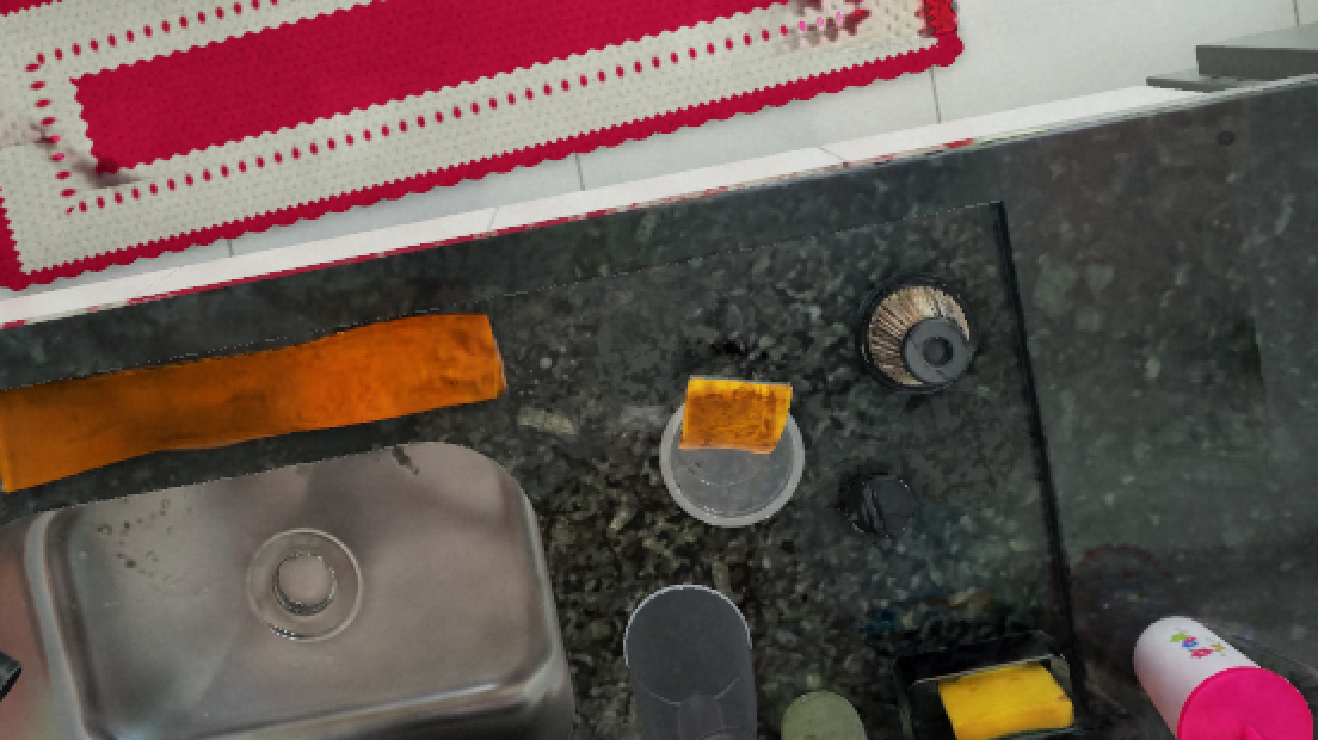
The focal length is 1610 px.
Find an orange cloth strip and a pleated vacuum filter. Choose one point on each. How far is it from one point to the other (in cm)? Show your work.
Orange cloth strip: at (404, 378), depth ≈ 125.6 cm
Pleated vacuum filter: at (930, 347), depth ≈ 118.0 cm
Offset in the image plane ≈ 39.4 cm
Depth offset = 125.6 - 118.0 = 7.6 cm
Total distance = √(offset in the image plane² + depth offset²) = √(39.4² + 7.6²) = 40.1 cm
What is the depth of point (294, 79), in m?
2.156
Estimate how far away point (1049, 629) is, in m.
1.275
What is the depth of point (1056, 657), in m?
1.221
